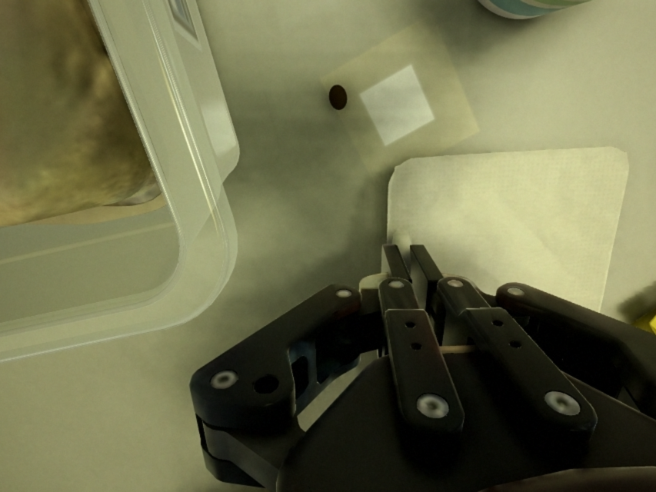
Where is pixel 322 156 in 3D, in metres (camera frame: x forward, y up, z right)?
(0.178, 0.044, -0.002)

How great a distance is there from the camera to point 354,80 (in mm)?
166

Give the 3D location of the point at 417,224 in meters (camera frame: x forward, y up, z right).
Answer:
(0.171, 0.010, 0.043)

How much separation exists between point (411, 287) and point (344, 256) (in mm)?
76

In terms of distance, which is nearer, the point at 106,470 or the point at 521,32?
the point at 521,32

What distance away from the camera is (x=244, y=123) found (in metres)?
0.174

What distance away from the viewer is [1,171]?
0.084m

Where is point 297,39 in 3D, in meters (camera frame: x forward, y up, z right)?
(0.162, 0.091, -0.013)

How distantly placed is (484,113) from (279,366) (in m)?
0.150

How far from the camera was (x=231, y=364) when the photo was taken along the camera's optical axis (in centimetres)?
8.8

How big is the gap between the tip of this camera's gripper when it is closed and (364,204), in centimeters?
3.7

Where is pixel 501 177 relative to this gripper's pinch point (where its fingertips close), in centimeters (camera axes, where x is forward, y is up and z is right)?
(0.6, 4.3, 5.1)

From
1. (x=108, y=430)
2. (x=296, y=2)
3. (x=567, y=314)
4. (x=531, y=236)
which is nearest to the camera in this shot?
(x=567, y=314)

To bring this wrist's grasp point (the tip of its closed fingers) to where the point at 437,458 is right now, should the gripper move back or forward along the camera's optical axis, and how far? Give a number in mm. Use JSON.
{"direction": "back", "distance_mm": 103}

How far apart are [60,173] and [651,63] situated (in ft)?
0.769

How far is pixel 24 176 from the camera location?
8.8cm

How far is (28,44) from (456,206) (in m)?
0.161

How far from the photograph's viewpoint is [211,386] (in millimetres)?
81

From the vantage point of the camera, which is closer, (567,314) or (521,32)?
(567,314)

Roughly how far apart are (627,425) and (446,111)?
0.141 m

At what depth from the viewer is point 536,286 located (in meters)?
0.195

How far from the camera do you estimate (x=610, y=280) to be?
0.642ft

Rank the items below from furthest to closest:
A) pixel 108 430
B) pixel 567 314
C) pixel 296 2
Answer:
pixel 108 430, pixel 296 2, pixel 567 314

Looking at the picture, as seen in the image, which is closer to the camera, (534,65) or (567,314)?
(567,314)

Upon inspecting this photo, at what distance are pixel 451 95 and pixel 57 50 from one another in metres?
0.147

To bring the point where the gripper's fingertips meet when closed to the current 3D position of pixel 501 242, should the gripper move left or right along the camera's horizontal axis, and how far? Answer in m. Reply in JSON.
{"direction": "right", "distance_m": 0.057}

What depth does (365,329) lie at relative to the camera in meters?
0.122
